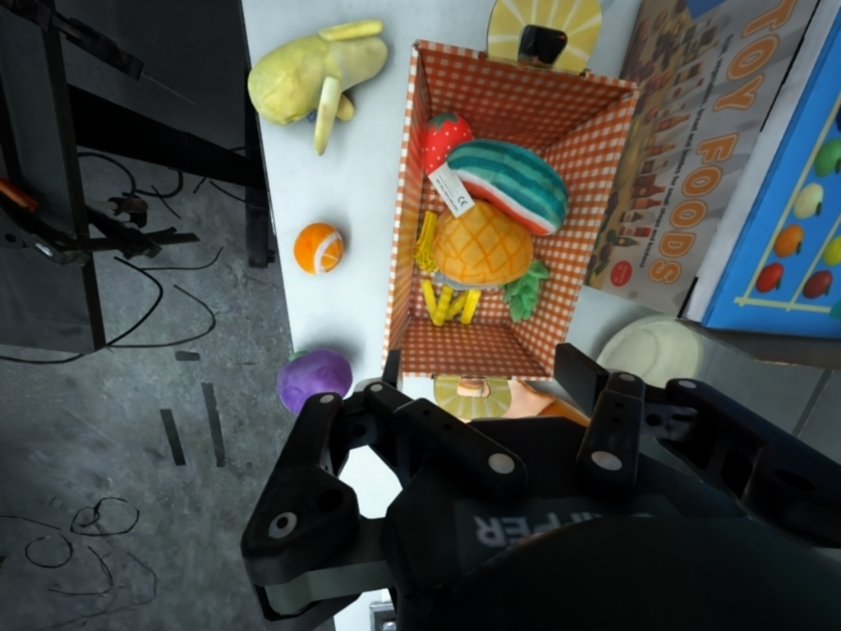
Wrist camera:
Moving forward 6 cm along where it's aimed, does the hand stay short of the orange pineapple plush toy located at (489, 255)?
Answer:
yes
Give the two-axis move, ignoring depth, that centers the gripper on the banana plush toy located at (282, 74).
Answer:
left 14 cm and up 19 cm
How far away from the viewer does the banana plush toy located at (282, 74) sit?
Answer:
approximately 23 cm
How long is a straight line from the fingertips to the orange ball located at (327, 242)?
Answer:
approximately 20 cm
What depth does the camera see the surface at (415, 388) at?
Answer:
approximately 40 cm
Which way and how far, horizontally and vertically, to line the fingers up with the orange pineapple plush toy located at (489, 255)?
Answer:
right 3 cm and up 5 cm
which direction should the robot hand go, and how much, to face the surface at (581, 18) straight on
Answer:
right 8 cm and up 21 cm
Vertically, in the gripper's view, how far is the surface at (664, 101) from the jaws' center line?
Answer:
up 18 cm
